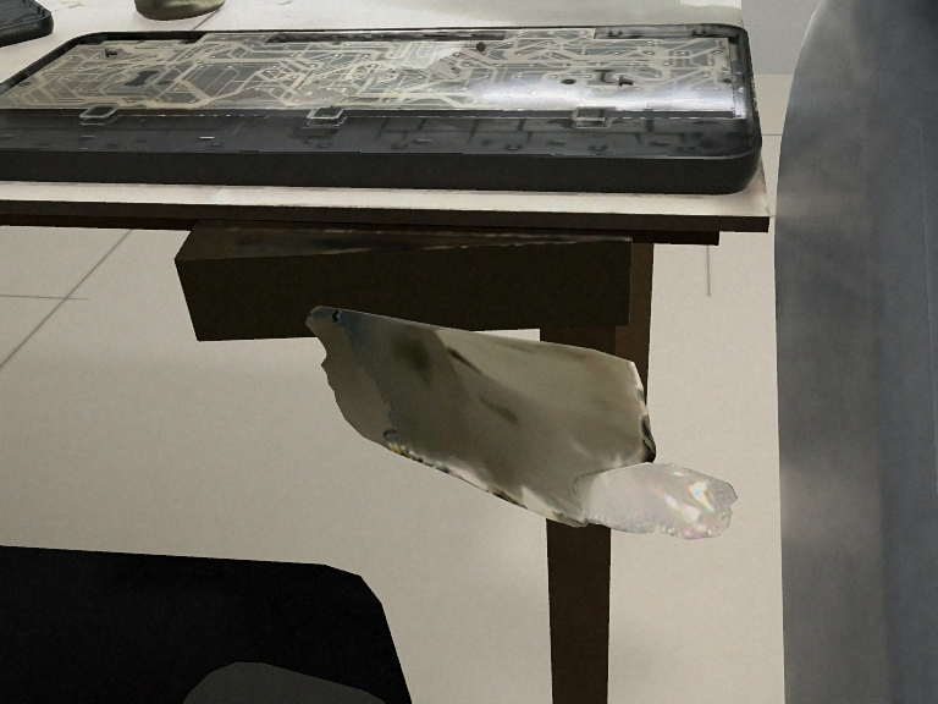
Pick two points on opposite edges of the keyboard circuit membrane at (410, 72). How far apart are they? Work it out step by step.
Actual size ≈ 42.9 cm
Endpoints: (39, 70), (731, 75)
Size in the image = √((731 − 39)² + (75 − 70)²) = 692 px
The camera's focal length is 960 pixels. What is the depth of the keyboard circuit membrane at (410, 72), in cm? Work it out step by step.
Depth = focal length × actual size / size in the image = 960 × 42.9 / 692 = 59.5 cm
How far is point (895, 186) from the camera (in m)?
0.20
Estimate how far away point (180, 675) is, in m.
0.57
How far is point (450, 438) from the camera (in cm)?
44.3
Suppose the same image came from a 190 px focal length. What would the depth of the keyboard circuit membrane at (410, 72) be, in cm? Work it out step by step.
Depth = focal length × actual size / size in the image = 190 × 42.9 / 692 = 11.8 cm
